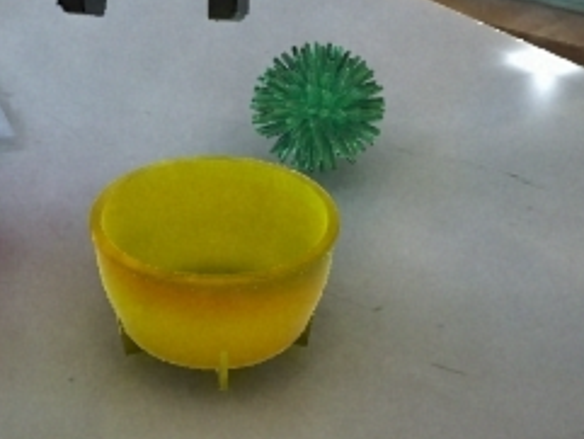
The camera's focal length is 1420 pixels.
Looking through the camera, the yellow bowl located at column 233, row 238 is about 36.8 centimetres away.
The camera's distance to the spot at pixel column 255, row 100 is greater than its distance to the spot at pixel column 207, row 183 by 5.7 centimetres.
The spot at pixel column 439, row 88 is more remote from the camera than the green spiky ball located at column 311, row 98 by 7.0 centimetres.
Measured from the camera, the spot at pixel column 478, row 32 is 52.2 centimetres away.
